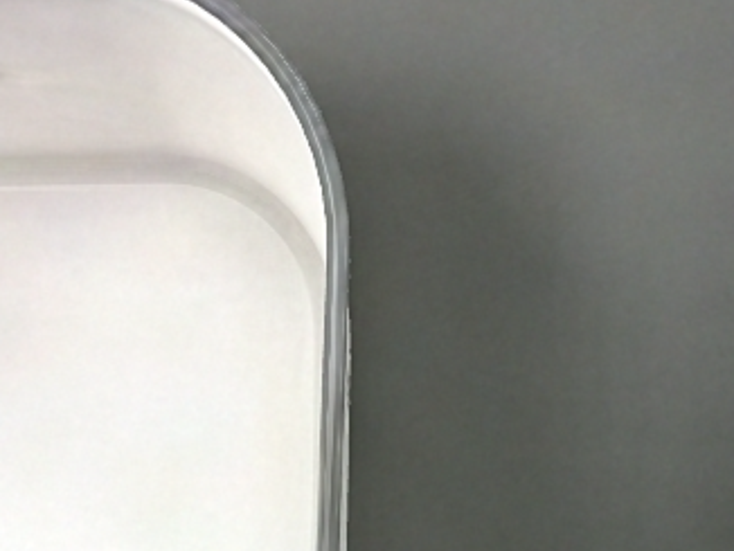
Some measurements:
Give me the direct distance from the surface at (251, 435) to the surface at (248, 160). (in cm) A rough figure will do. The actual distance between the surface at (251, 435) and the surface at (248, 160) is close to 5 cm.
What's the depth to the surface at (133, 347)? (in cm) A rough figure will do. In camera coordinates, the surface at (133, 347) has a depth of 23 cm.
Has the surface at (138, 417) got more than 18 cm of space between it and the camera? yes
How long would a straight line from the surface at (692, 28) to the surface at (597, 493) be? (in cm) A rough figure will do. In the real scene, the surface at (692, 28) and the surface at (597, 493) are separated by 9 cm, point to point.
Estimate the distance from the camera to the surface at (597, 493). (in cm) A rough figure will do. The surface at (597, 493) lies at roughly 22 cm from the camera.
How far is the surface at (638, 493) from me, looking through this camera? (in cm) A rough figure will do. The surface at (638, 493) has a depth from the camera of 22 cm.
